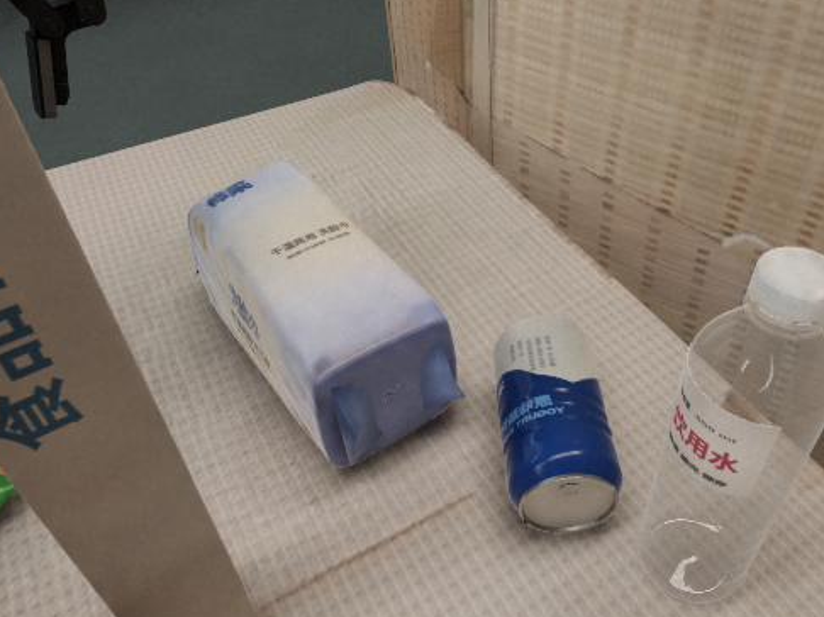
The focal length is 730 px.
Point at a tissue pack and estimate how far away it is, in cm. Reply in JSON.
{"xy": [353, 372], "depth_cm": 39.1}
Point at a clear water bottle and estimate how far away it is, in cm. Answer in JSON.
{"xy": [780, 377], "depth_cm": 27.4}
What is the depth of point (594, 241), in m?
0.880
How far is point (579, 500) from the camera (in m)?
0.397
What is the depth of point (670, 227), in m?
0.806
